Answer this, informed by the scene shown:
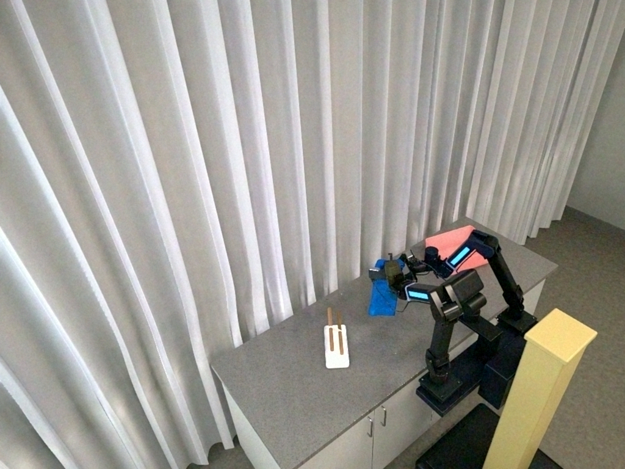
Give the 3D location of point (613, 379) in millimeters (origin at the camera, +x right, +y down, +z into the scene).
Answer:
(1851, 893, 2773)

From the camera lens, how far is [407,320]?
2201 millimetres

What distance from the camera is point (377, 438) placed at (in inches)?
82.34

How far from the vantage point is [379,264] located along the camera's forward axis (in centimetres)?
197.0

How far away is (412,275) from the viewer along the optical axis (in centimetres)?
200.3

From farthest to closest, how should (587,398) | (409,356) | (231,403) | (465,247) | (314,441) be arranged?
(587,398) → (231,403) → (409,356) → (465,247) → (314,441)

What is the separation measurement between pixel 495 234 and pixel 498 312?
0.635m

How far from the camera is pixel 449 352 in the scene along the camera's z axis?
2071mm

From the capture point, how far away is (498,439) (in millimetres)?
1888

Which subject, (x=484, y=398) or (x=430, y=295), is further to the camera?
(x=484, y=398)

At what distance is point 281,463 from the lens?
168.2 cm

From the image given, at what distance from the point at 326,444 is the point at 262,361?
48.2 centimetres

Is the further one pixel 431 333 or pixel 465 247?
pixel 431 333

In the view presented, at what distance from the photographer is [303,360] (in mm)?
2046

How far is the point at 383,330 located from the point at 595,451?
55.59 inches

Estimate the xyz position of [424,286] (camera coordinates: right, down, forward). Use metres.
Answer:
(0.403, 0.188, 1.620)

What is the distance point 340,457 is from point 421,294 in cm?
85.3
